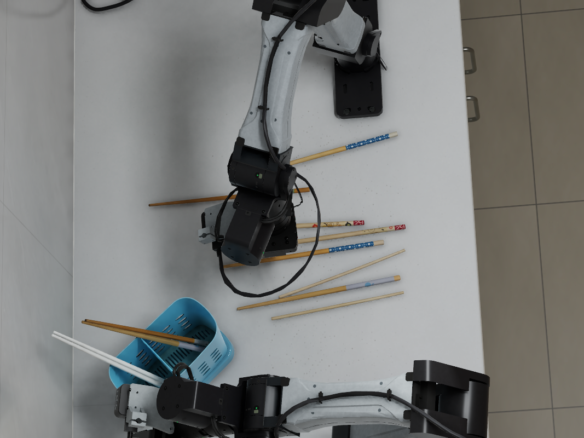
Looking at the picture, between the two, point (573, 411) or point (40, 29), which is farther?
point (573, 411)

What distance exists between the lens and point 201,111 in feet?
9.436

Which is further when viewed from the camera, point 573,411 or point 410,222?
point 573,411

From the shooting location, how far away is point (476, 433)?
7.556ft

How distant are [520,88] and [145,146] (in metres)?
1.060

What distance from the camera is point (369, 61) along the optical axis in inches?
111.09

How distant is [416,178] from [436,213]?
0.063m

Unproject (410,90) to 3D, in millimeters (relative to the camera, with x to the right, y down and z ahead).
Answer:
(179, -195, 2837)

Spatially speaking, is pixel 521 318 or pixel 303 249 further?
pixel 521 318

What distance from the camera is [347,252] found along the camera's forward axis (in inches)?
109.05

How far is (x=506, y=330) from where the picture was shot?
3.530 metres

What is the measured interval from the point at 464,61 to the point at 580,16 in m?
0.245

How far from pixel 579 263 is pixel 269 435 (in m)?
1.324

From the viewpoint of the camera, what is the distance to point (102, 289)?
280.8cm

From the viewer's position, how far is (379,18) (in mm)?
2882

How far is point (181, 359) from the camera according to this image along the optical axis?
2.734m

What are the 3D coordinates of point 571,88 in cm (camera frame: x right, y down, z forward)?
(54.5, -25.5, 366.4)
